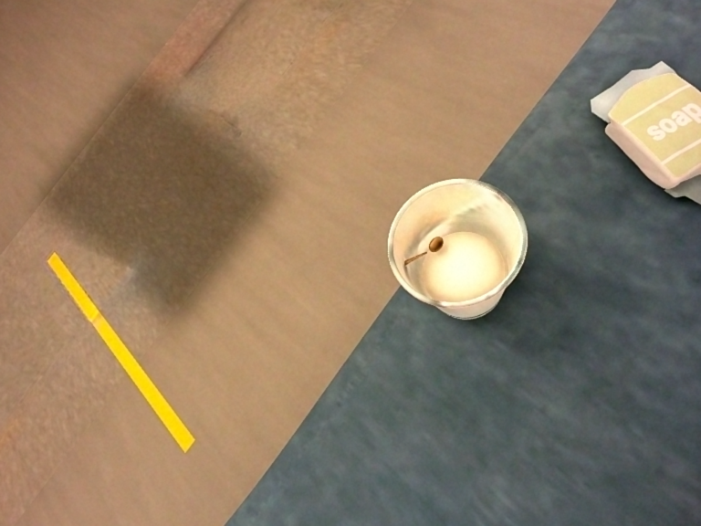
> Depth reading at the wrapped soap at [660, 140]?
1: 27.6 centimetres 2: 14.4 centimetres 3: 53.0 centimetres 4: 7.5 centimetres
1
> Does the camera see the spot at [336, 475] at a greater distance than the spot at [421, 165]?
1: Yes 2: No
2
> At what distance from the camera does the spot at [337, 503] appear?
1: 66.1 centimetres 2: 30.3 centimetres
2
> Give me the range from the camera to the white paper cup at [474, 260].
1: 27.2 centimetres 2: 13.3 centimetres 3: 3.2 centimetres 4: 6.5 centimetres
1
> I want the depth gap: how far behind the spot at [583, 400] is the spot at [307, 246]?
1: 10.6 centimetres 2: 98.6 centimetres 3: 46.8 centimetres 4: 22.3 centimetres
2
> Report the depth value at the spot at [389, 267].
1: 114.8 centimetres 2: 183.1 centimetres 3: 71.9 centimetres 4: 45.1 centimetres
1
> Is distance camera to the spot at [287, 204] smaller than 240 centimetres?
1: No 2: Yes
2
